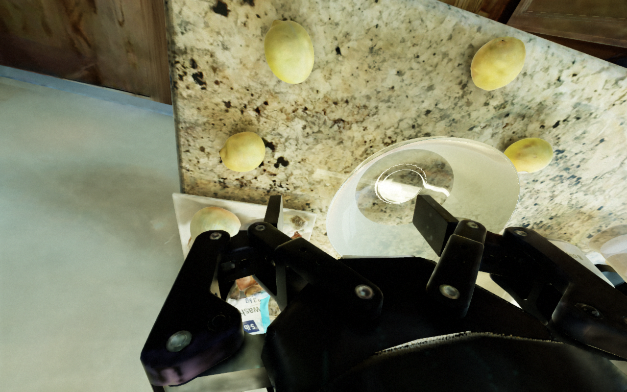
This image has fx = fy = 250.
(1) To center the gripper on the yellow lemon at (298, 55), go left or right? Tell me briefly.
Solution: Looks like left.
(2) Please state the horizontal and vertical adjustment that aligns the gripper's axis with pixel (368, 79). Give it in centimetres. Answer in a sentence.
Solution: Correction is 6.8 cm right and 8.1 cm up.
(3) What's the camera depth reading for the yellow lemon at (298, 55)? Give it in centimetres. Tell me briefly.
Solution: Close to 29.4 cm.
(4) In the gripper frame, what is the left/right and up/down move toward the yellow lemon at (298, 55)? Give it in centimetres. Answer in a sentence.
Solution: You'd move 3.2 cm left and 10.5 cm up.
